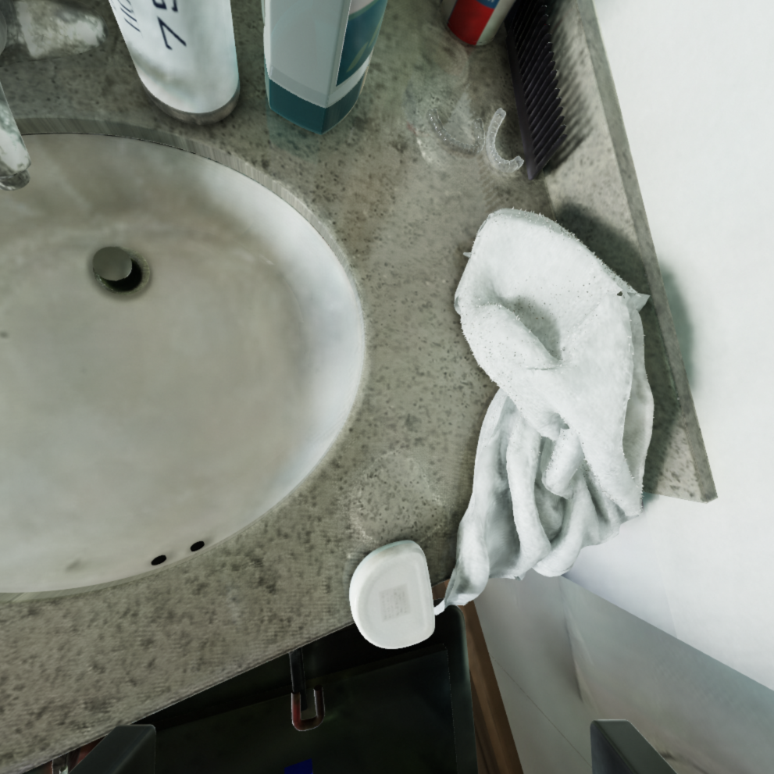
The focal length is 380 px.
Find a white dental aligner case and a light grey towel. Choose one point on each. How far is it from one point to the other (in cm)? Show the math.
White dental aligner case: at (397, 590), depth ≈ 30.9 cm
Light grey towel: at (558, 497), depth ≈ 38.2 cm
Difference across the image ≈ 17.3 cm
Depth difference = 38.2 - 30.9 = 7.3 cm
Distance = sqrt(difference across the image^2 + depth difference^2) = sqrt(17.3^2 + 7.3^2) = 18.8 cm
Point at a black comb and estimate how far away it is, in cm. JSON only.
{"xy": [529, 83], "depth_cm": 36.2}
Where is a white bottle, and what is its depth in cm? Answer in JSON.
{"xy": [172, 44], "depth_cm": 23.8}
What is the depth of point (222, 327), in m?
0.441
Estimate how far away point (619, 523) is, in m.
0.383
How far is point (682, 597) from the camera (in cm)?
40.2
